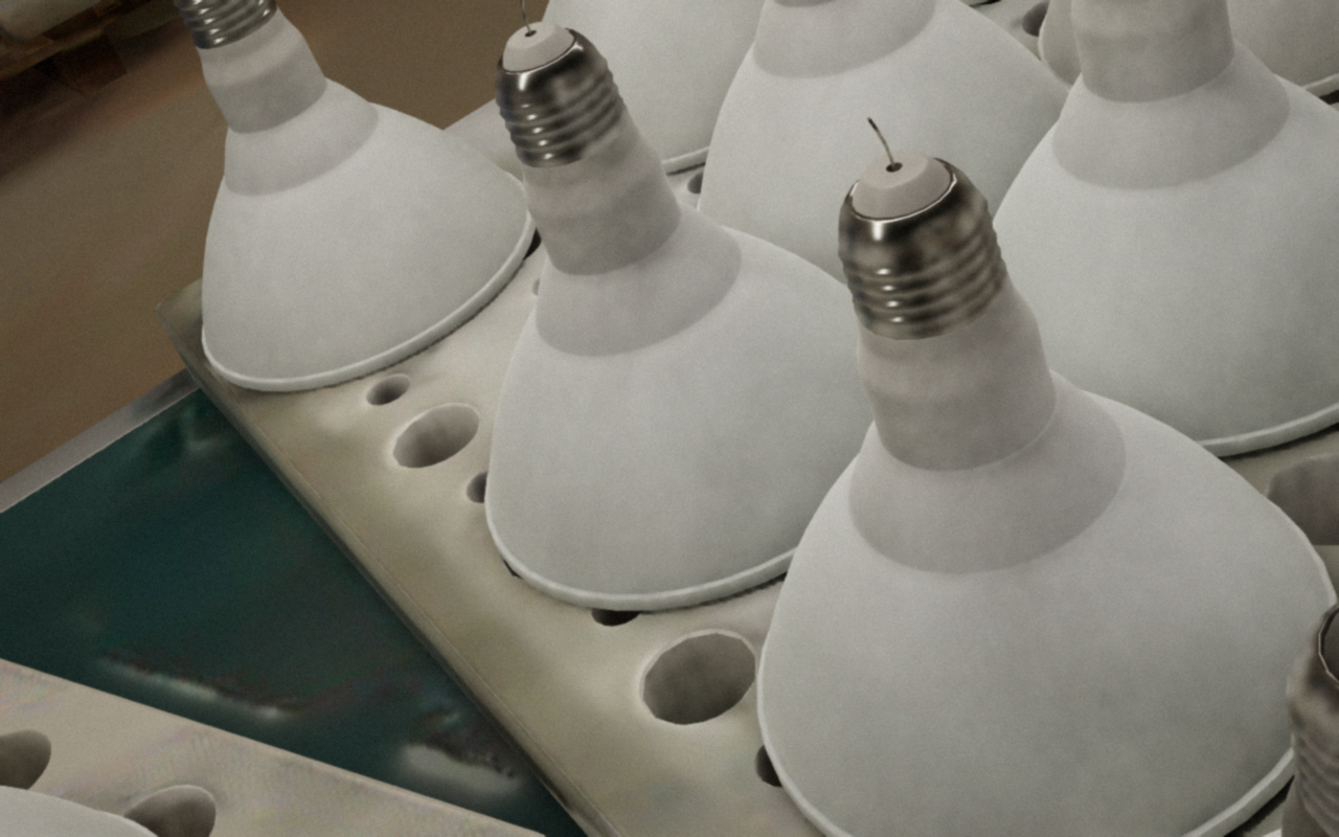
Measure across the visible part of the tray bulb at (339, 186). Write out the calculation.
True size ≈ 9.5 cm
Edges: (216, 197), (509, 172)
Size in pixels = √((509 - 216)² + (197 - 172)²) = 294 px
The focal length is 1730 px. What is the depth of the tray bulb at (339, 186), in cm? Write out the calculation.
Depth = focal length · true size / size in pixels = 1730 · 9.5 / 294 = 55.9 cm
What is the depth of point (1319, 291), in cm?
37.7
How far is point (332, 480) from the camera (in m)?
0.495
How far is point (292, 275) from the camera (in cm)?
52.9
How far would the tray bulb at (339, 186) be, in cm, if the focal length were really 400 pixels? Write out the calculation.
Depth = focal length · true size / size in pixels = 400 · 9.5 / 294 = 12.9 cm
